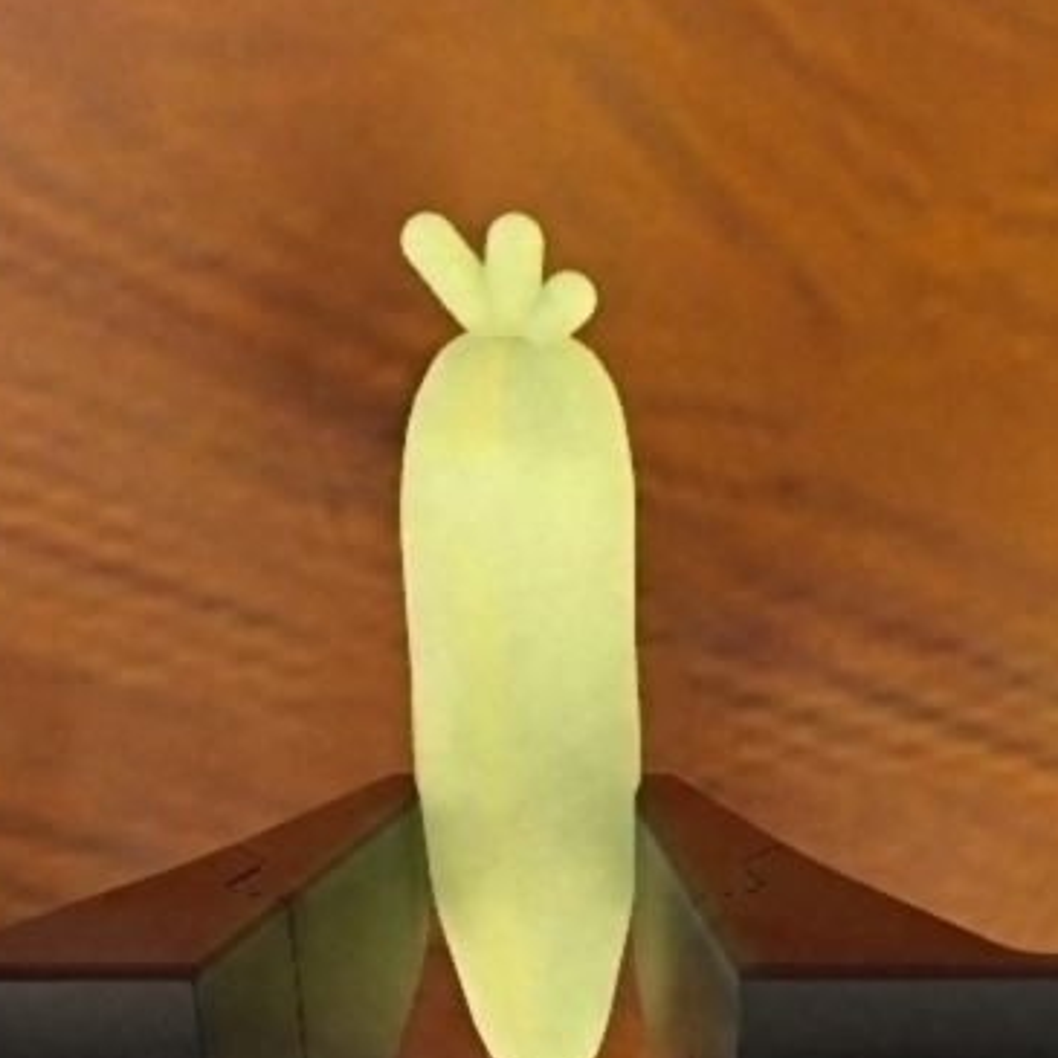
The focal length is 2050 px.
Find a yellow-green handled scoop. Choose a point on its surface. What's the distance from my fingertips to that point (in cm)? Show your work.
Where the fingertips would meet: pixel (549, 806), depth: about 20.7 cm
Yellow-green handled scoop: pixel (537, 943), depth: about 20.3 cm
Forward = object depth - fingertip depth = 20.3 - 20.7 = -0.4 cm
Right of the fingertips: about -0.1 cm
Down from the fingertips: about 1.3 cm
Distance = sqrt(forward^2 + right^2 + down^2) = sqrt((-0.4)^2 + (-0.1)^2 + 1.3^2) = 1.4 cm
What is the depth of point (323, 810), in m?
0.185
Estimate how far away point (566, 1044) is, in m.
0.215
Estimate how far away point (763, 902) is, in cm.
15.0
